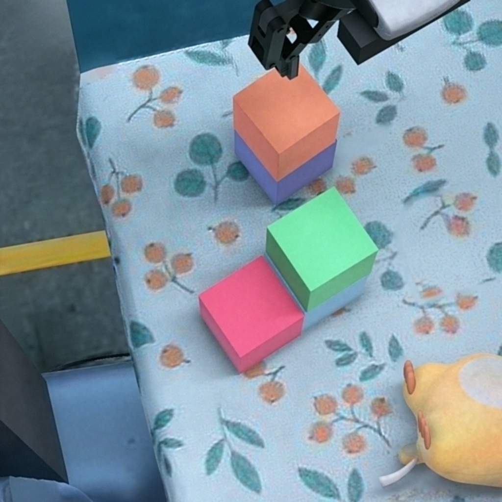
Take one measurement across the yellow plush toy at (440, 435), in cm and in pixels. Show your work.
Physical size ≈ 10.3 cm
Edge pixels: (440, 363), (440, 475)
Size in the image = 475 - 363 = 112 px
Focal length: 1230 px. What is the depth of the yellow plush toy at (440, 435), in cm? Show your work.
Distance from the camera = focal length × physical size / size in the image = 1230 × 10.3 / 112 = 113.1 cm
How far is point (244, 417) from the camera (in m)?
1.163
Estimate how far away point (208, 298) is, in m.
1.125
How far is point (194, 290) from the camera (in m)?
1.201
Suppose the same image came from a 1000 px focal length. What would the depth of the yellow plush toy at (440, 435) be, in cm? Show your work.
Distance from the camera = focal length × physical size / size in the image = 1000 × 10.3 / 112 = 92.0 cm
